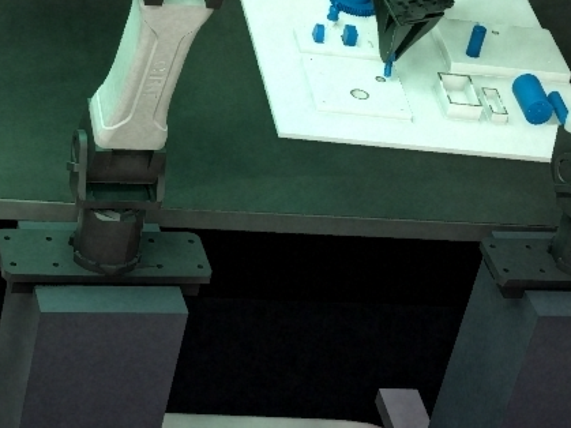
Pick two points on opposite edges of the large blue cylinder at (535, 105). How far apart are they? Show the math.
Real span ≈ 6.4 cm
Endpoints: (520, 75), (544, 122)
Apparent span = sqrt((544 - 520)^2 + (122 - 75)^2) = 53 px
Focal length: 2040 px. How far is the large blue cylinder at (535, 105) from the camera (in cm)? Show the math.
Depth = focal length * real span / apparent span = 2040 * 6.4 / 53 = 246.3 cm
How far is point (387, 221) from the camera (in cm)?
210.1
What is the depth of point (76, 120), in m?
2.135
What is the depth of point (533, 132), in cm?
229.5
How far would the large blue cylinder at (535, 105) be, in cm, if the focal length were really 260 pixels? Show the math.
Depth = focal length * real span / apparent span = 260 * 6.4 / 53 = 31.4 cm
